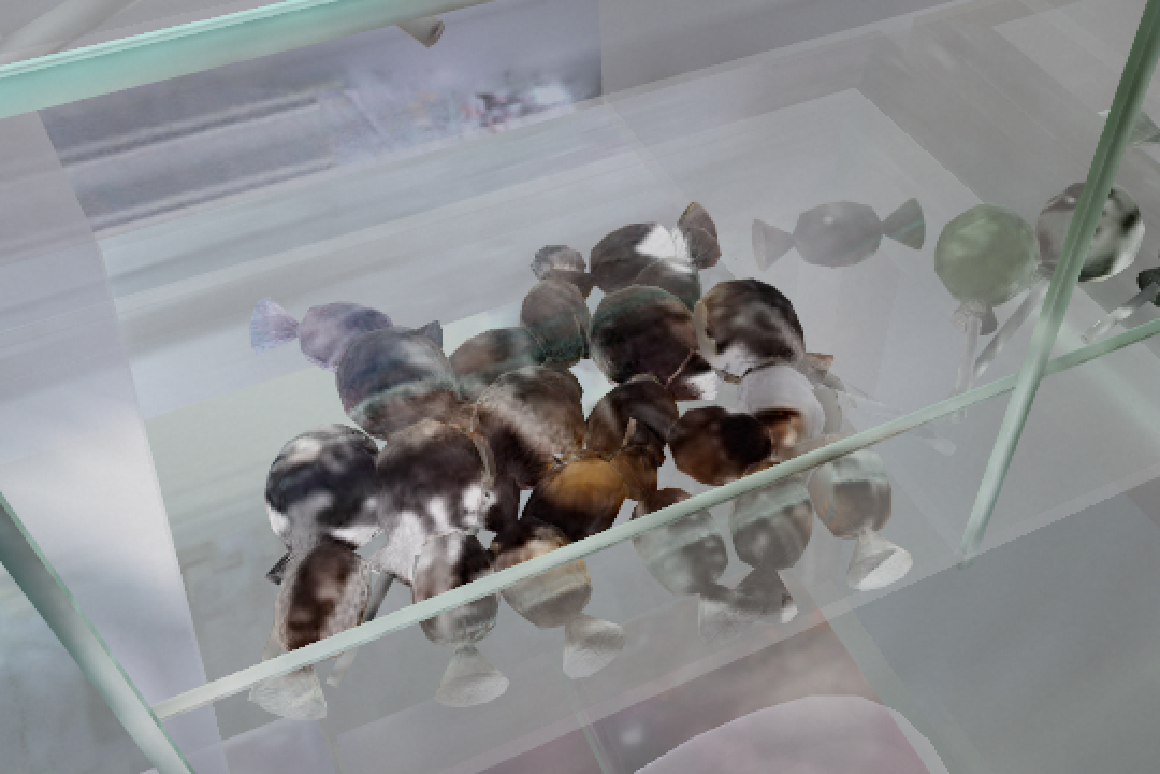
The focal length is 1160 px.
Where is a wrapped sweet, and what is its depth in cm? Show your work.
Pixel: (896, 564)
Opposite edges: (861, 575), (910, 558)
Span in pixels = √((910 - 861)² + (575 - 558)²) = 52 px
Actual span ≈ 1.0 cm
Distance from the camera = focal length · actual span / span in pixels = 1160 · 1.0 / 52 = 22.3 cm
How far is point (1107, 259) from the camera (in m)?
0.280
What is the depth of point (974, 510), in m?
0.228
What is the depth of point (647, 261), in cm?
28.2
